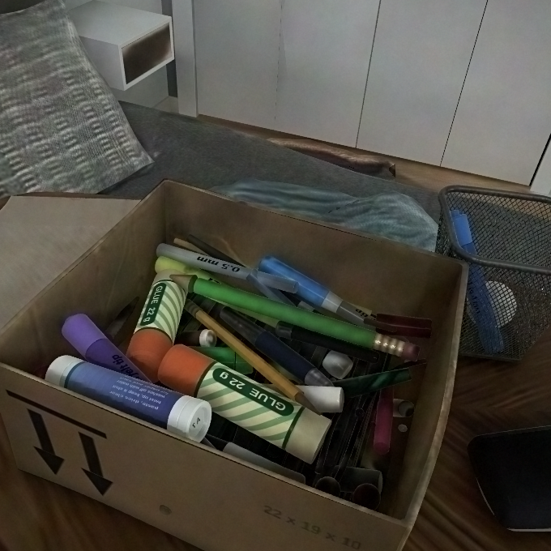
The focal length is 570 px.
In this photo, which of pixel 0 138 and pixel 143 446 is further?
pixel 0 138

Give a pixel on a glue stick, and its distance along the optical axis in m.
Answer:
[155,314], 0.373 m

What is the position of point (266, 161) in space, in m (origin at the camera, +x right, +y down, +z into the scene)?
(-0.023, -0.308, 1.557)

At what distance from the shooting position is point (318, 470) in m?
0.300

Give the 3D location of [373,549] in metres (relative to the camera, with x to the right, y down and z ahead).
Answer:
(0.044, 0.122, 0.255)

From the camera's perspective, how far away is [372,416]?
399mm

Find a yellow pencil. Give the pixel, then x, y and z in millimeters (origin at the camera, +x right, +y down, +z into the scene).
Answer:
[292, 389], at (9, 62, 312)

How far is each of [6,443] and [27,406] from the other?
92 mm

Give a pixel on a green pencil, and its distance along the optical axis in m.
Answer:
[309,319], 0.374 m

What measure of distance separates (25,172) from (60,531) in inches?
39.93

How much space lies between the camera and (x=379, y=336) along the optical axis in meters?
0.361

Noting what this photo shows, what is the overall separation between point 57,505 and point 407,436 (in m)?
0.229

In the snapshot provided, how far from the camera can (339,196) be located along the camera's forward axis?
4.196ft

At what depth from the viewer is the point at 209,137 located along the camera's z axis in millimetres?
1637

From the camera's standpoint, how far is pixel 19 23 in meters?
1.274

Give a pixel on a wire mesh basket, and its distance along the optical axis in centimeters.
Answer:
[510, 350], 44.7 centimeters

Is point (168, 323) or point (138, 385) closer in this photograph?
point (138, 385)

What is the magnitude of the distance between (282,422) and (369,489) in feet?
0.191

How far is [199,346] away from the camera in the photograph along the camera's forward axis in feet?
1.229

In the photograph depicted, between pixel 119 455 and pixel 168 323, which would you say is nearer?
pixel 119 455

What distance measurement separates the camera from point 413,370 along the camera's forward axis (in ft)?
1.445
